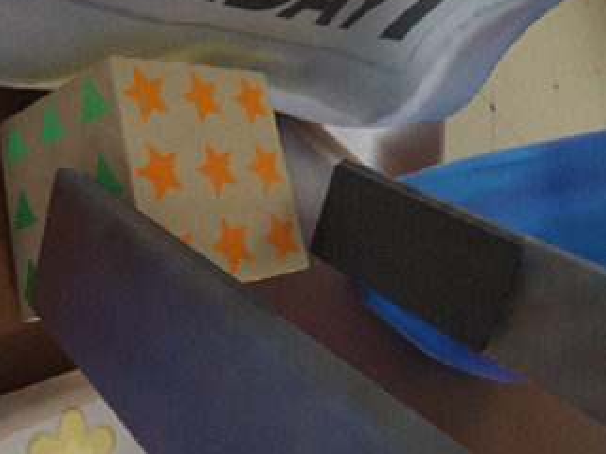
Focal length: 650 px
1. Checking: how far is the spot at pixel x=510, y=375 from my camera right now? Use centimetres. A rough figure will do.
Approximately 33 cm.
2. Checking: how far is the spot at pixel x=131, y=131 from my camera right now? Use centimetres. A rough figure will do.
Approximately 14 cm.
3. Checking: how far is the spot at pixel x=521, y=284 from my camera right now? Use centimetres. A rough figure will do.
Approximately 17 cm.
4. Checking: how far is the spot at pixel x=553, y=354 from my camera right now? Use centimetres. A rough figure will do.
Approximately 16 cm.
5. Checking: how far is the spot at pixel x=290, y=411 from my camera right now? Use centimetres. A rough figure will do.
Approximately 8 cm.
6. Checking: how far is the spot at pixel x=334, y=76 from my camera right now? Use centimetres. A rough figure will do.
Approximately 23 cm.
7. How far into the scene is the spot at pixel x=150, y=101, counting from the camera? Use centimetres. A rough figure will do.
That's 14 cm.
